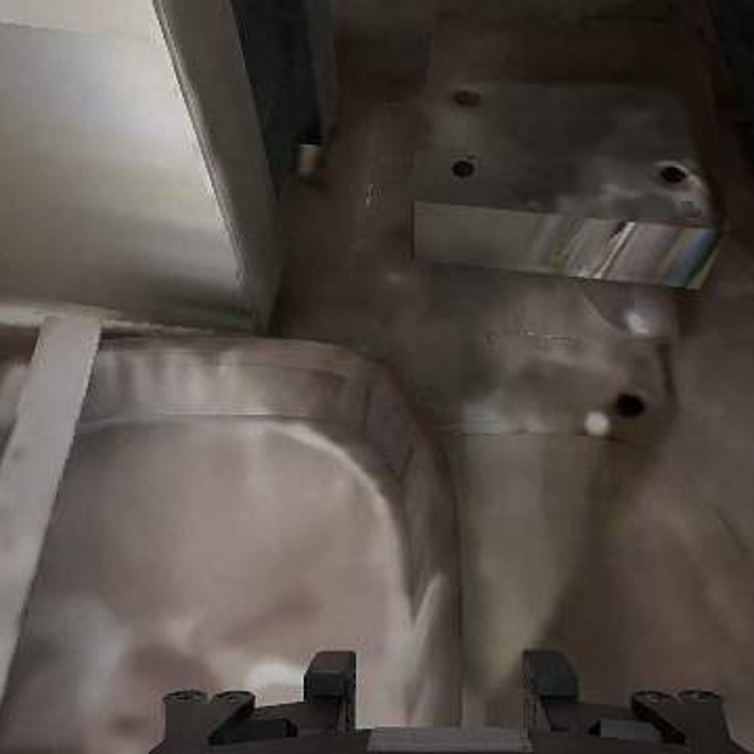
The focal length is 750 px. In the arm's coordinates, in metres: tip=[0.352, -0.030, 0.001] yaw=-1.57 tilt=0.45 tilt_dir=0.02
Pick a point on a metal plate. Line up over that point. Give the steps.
Metal plate: pixel (530, 143)
Spot straight below the gripper: (437, 712)
Error right in the picture ≈ 0.038 m
Error up in the picture ≈ 0.200 m
Picture right, in the arm's axes = (cos(yaw), sin(yaw)) = (cos(-1.57), sin(-1.57)) = (0.001, -1.000)
Picture up, in the arm's axes = (-sin(yaw), cos(yaw)) = (1.000, 0.001)
Move = error right × picture right + error up × picture up = 0.038 × (0.001, -1.000) + 0.200 × (1.000, 0.001) = (0.200, -0.038) m
Goal = tip + move = (0.352, -0.030) + (0.200, -0.038) = (0.552, -0.068) m
Length of the move = √(0.200² + (-0.038)²) = 0.204 m
Lined up before moving (within 0.02 m)? 0.204 ≥ 0.02, so no
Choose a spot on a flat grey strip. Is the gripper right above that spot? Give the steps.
Flat grey strip: pixel (5, 572)
Spot straight below the gripper: (437, 712)
Error right in the picture ≈ -0.102 m
Error up in the picture ≈ 0.030 m
Picture right, in the arm's axes = (cos(yaw), sin(yaw)) = (cos(-1.57), sin(-1.57)) = (0.001, -1.000)
Picture up, in the arm's axes = (-sin(yaw), cos(yaw)) = (1.000, 0.001)
Move = error right × picture right + error up × picture up = -0.102 × (0.001, -1.000) + 0.030 × (1.000, 0.001) = (0.030, 0.102) m
Goal = tip + move = (0.352, -0.030) + (0.030, 0.102) = (0.382, 0.072) m
Length of the move = √(0.030² + 0.102²) = 0.106 m
Lined up (within 0.02 m)? 0.106 ≥ 0.02, so no
